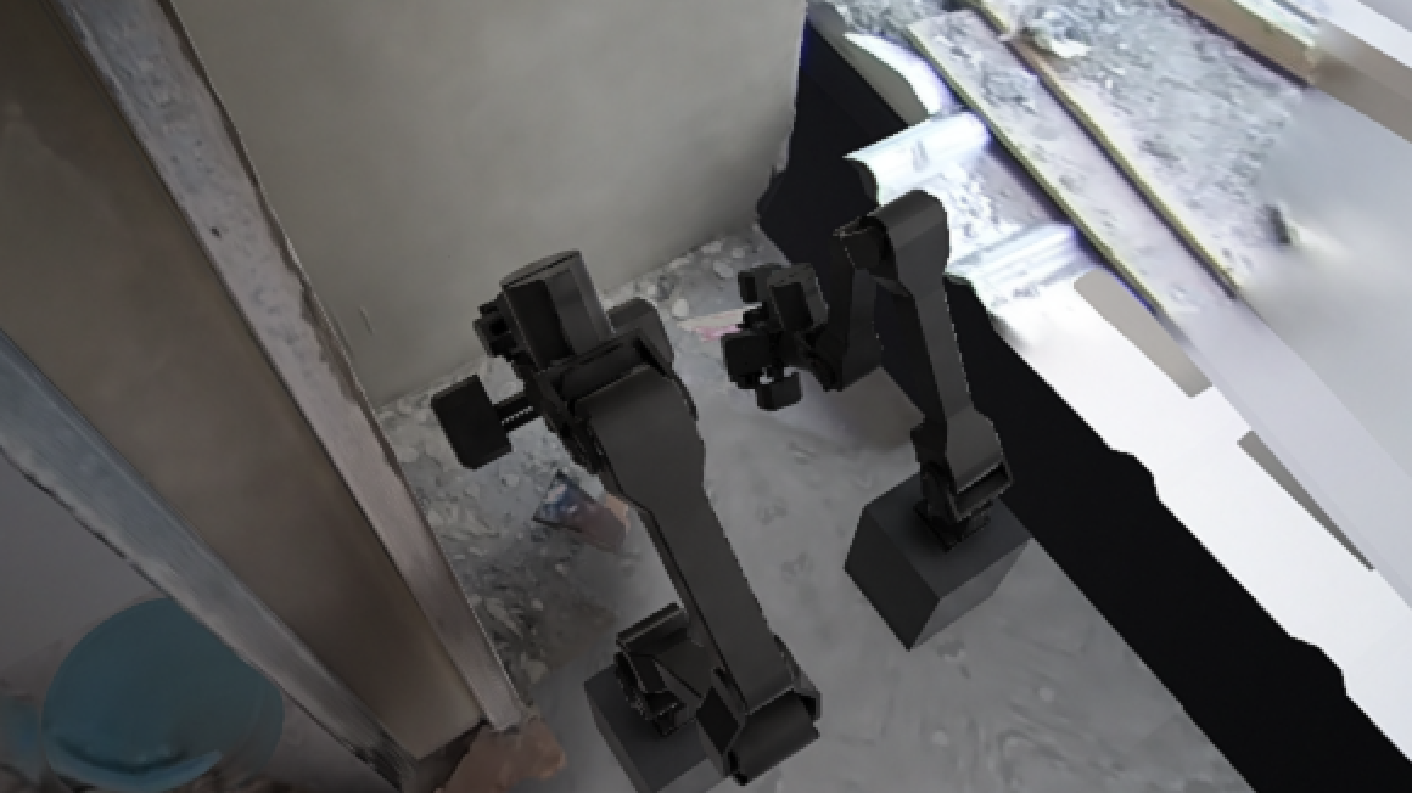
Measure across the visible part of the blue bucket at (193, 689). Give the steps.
Real size ≈ 29.1 cm
Edge pixels: (68, 652), (233, 786)
Size in pixels = √((233 − 68)² + (786 − 652)²) = 213 px
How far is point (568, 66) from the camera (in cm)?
120.0
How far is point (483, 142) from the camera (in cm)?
121.2
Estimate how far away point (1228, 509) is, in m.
1.08
